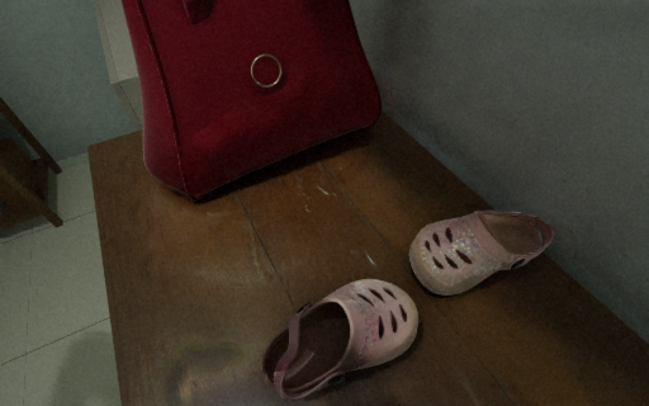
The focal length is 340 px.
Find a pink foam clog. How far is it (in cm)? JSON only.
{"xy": [290, 371], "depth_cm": 30.7}
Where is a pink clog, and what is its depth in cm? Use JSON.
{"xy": [484, 235], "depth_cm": 34.2}
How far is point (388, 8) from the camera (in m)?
0.53
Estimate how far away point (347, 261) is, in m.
0.40
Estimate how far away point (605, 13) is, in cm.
28.7
